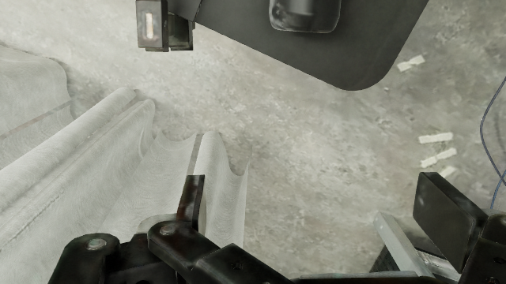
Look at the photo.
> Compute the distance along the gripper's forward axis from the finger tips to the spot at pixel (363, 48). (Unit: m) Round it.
0.17 m
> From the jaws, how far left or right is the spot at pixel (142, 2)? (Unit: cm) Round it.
9 cm left
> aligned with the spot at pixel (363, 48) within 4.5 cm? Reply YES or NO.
NO
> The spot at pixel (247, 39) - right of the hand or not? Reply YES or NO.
NO
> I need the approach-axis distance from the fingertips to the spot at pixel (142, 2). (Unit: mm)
128 mm
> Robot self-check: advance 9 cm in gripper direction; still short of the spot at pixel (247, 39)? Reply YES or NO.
YES
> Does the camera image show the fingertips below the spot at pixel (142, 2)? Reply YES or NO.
YES
